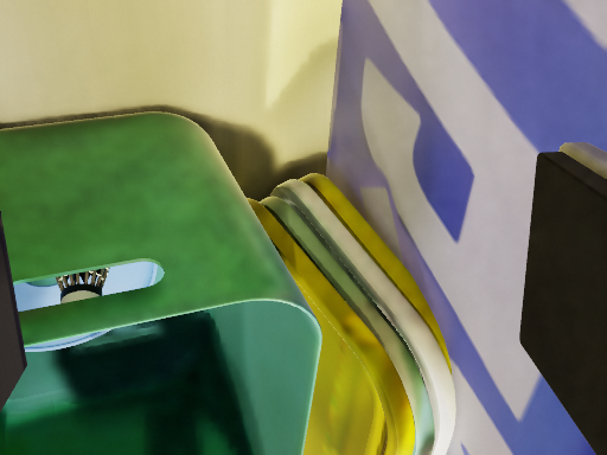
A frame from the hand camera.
**Tell me if the stacked bin lids @ 347,218 is nearer to the camera than 100 centimeters. (Y/N)**
Y

**How far would I have to move to get from the stacked bin lids @ 347,218 to the spot at 298,172 in a straight line (centimetres)?**
9.2 centimeters

**Depth reading at the spot at 242,447 (centimetres)?**
Maybe 59.9 centimeters.

**Depth of the spot at 298,172 from the viewer (centimetres)?**
Depth: 56.7 centimeters.

**please estimate depth for the spot at 273,225
I need it in centimetres.**
It's 49.8 centimeters away.

**Can you tell me which is farther away, the spot at 179,346 or the spot at 51,332?**
The farther one is the spot at 179,346.

**Check if the spot at 509,88 is closer to camera than the spot at 330,446. (Y/N)**
Y

**So how far is the spot at 51,332 from the spot at 509,88 (centimetres)?**
Just about 22.3 centimeters.

